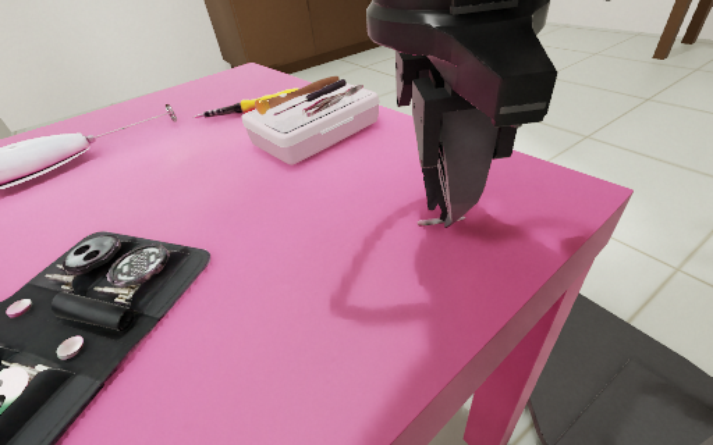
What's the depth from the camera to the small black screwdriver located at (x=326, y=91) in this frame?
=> about 33.7 cm
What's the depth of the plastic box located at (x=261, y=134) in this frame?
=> about 30.7 cm
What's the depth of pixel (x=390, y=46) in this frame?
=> about 13.8 cm
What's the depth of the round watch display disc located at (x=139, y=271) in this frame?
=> about 20.6 cm
